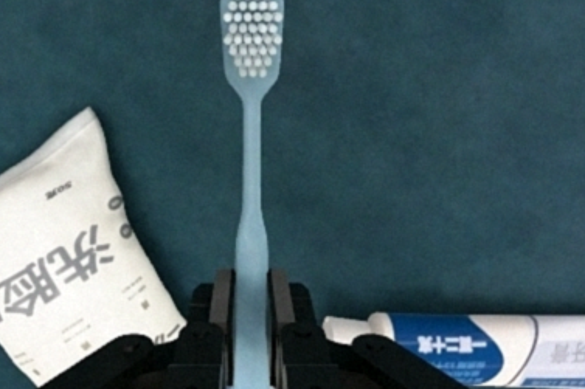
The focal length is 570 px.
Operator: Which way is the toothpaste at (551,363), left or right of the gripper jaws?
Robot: right
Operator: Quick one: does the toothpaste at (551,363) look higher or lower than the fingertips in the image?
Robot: lower
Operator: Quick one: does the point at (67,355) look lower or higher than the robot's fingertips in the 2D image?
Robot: lower
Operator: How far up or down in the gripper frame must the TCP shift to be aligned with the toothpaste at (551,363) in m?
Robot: down: 0.08 m
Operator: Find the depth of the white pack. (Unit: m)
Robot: roughly 0.28 m
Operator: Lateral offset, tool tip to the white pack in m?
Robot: left: 0.10 m
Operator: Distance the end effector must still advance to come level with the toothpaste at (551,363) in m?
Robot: roughly 0.08 m
